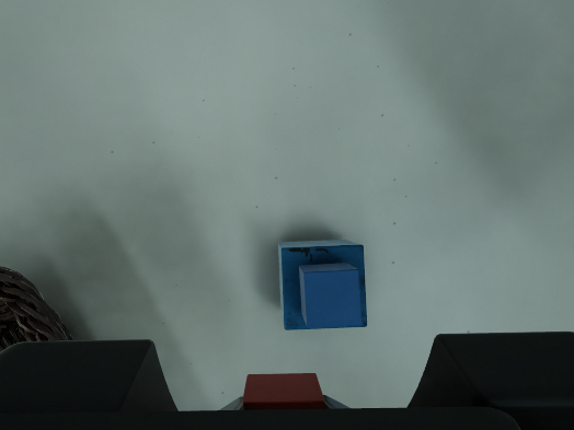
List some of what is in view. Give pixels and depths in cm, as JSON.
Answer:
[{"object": "small dark blue block", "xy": [334, 292], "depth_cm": 21.0}]

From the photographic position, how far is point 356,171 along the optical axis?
29.0 centimetres

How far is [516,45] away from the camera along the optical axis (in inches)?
11.70

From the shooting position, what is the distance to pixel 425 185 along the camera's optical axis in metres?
0.29

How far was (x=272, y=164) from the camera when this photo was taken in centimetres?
28.7

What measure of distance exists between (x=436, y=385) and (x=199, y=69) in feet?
0.91

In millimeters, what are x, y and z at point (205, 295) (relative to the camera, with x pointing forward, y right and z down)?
(284, -60, 59)

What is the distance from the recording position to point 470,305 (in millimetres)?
296

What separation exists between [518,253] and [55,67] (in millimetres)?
369

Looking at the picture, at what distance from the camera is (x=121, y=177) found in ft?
0.92

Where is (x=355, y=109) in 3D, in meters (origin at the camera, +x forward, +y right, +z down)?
(0.290, 0.050, -0.078)

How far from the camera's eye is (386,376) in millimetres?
292

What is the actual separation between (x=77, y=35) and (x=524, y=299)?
38.3 centimetres

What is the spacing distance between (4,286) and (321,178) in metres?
0.21

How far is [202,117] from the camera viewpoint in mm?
283

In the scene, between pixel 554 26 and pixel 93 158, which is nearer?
pixel 93 158
